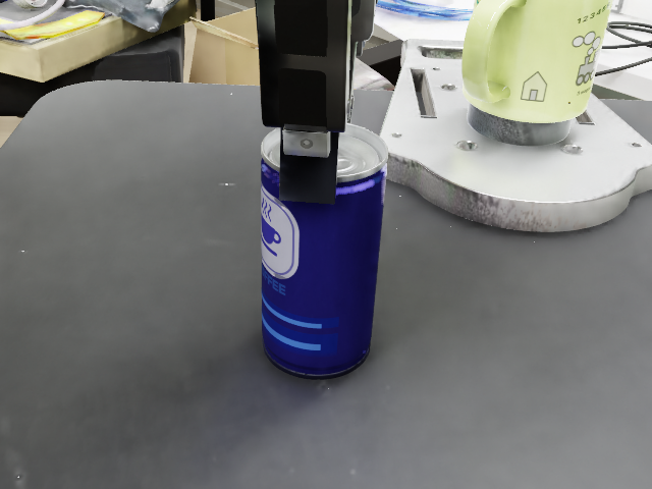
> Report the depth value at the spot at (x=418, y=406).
About 34.6 cm.
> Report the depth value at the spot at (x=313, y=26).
About 22.5 cm.
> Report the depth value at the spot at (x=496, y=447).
About 32.8 cm.
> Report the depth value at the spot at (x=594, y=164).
About 50.3 cm.
